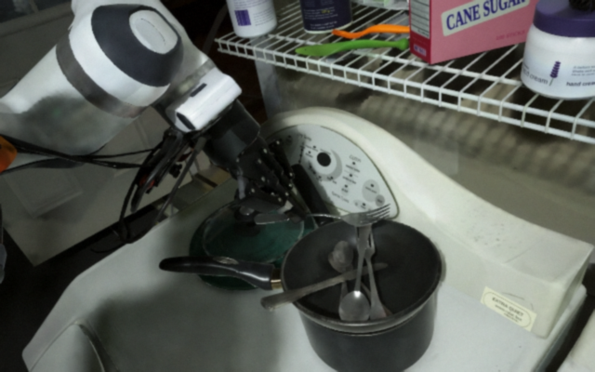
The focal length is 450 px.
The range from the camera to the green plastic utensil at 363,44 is 655 mm.
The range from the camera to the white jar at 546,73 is 468 mm.
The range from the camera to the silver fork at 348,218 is 584 mm.
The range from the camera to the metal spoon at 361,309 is 552 mm.
